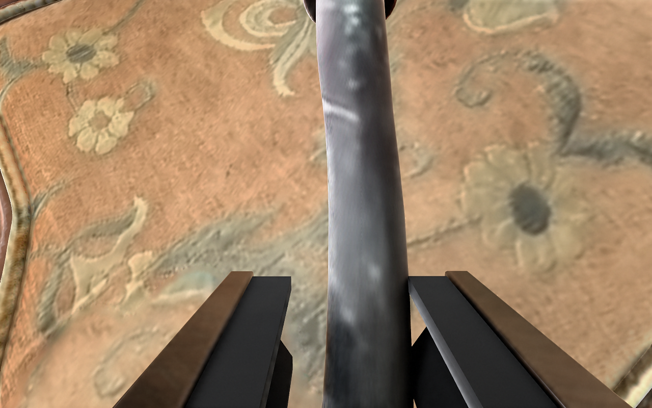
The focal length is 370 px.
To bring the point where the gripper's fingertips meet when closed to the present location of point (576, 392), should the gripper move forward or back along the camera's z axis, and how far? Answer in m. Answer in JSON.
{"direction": "back", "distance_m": 0.034}

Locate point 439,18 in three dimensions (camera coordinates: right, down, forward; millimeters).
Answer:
(52, -86, 172)

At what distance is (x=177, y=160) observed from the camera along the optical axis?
7.35 inches

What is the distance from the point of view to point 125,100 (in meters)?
0.208

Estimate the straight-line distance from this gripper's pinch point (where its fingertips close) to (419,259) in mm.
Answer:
75

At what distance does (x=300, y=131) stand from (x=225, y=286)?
11.8 cm

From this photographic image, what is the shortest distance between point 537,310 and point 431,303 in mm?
98

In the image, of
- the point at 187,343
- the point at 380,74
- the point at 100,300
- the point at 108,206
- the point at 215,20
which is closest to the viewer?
the point at 187,343

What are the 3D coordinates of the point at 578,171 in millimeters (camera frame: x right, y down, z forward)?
(95, -12, 140)

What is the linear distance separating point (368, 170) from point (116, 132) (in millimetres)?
175

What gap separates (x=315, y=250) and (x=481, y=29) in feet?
0.394

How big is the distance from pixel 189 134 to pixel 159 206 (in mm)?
41

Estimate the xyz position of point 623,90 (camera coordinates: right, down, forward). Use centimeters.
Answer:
(11.4, -4.3, 14.2)

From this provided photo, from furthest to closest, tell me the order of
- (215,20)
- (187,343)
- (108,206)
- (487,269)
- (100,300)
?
(215,20) → (108,206) → (100,300) → (487,269) → (187,343)

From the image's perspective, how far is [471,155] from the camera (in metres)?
0.148

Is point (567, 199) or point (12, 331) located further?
point (12, 331)

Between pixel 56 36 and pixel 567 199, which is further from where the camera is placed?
pixel 56 36

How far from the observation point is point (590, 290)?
13.6 centimetres

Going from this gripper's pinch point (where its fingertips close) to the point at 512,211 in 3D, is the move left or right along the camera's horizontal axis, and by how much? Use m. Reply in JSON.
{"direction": "right", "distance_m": 0.066}

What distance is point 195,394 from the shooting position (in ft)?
0.130

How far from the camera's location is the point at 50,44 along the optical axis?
0.230m

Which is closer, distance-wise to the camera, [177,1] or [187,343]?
[187,343]

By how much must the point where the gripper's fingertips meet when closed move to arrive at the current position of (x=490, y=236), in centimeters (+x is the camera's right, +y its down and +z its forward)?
(5.7, -1.2, 6.7)

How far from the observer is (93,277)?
164 millimetres

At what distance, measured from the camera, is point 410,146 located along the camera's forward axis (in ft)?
0.508

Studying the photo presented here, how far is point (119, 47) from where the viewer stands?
8.83 inches

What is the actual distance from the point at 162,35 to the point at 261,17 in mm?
63
